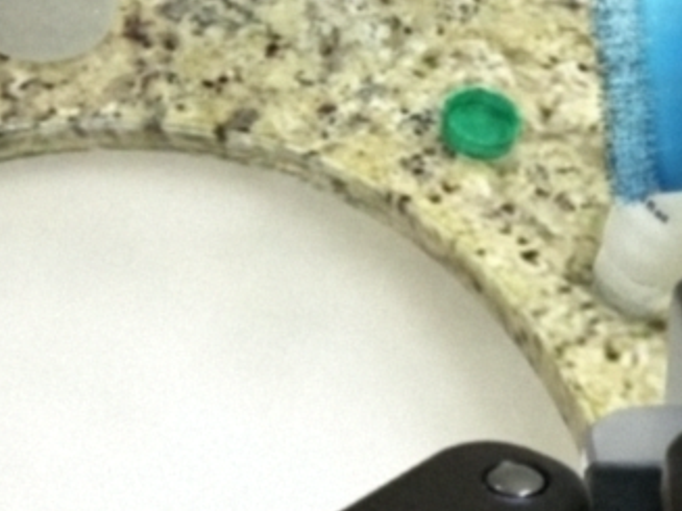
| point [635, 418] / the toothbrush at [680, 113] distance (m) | 0.03 |
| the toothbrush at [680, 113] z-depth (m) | 0.15 |
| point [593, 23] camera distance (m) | 0.15 |
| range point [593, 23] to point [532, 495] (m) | 0.06 |
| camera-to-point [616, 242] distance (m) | 0.52 |
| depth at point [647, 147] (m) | 0.15 |
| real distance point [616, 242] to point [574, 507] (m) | 0.42 |
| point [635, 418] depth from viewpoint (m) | 0.13 |
